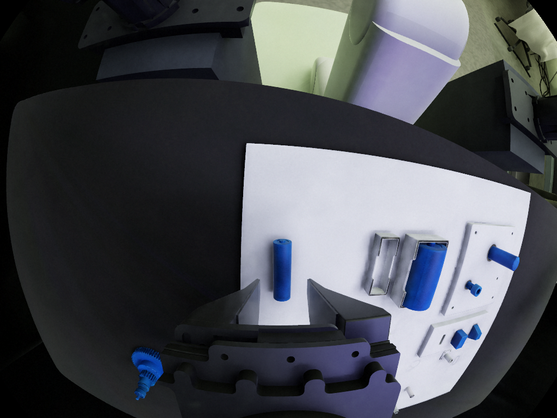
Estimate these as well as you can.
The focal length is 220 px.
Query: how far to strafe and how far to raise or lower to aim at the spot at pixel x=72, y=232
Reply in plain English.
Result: Correction is 0.244 meters left and 0.031 meters up.
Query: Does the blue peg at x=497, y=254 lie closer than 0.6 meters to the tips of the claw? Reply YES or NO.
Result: YES.
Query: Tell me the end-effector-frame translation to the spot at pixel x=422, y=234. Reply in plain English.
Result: In the end effector's own frame, reaching the spot at pixel x=422, y=234 takes a move of 0.130 meters right, 0.034 meters up and 0.022 meters forward.
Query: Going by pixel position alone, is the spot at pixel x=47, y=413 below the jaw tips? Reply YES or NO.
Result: YES.
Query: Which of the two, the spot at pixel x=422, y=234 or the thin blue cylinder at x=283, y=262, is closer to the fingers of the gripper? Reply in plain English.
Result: The thin blue cylinder at x=283, y=262 is the nearer one.
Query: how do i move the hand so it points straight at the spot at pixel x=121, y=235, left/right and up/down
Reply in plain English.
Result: 0.159 meters left and 0.031 meters up should do it.
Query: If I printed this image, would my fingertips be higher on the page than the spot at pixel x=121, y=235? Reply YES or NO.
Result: NO.
